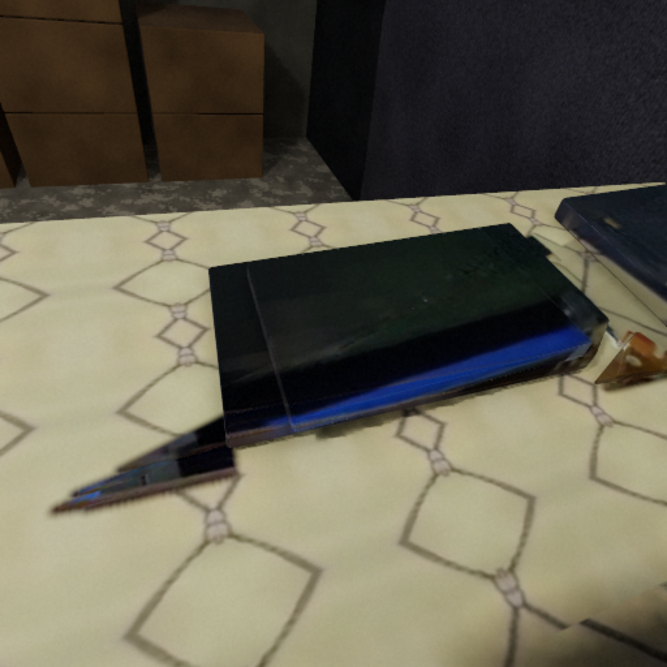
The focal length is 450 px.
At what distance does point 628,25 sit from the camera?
602 mm

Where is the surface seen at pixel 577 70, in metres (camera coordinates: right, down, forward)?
(0.364, -0.391, 0.674)

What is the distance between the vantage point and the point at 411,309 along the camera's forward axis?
0.265 m

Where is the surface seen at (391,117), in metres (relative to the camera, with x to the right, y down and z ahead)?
(0.153, -0.569, 1.193)

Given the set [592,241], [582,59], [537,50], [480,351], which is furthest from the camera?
[537,50]

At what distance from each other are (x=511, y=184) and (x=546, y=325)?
655 millimetres

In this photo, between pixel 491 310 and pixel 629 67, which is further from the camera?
pixel 629 67

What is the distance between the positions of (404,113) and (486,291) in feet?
3.254

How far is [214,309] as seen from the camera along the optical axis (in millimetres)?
262

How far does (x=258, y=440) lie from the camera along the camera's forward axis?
21.7 centimetres

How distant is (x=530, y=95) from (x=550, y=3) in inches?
5.11

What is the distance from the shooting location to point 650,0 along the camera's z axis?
1.885ft

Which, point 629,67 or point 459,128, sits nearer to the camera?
point 629,67

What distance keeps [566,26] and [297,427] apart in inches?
31.23

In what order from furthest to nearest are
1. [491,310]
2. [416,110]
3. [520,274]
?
1. [416,110]
2. [520,274]
3. [491,310]

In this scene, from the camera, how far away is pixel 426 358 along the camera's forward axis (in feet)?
0.779

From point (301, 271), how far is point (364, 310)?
49 mm

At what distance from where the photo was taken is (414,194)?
1158mm

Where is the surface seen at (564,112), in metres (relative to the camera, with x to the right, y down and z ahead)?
(0.358, -0.342, 0.700)

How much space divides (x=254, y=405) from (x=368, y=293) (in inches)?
3.88

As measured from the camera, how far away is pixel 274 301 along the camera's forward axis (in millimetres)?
255

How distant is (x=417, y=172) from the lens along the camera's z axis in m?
1.127

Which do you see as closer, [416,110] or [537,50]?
[537,50]
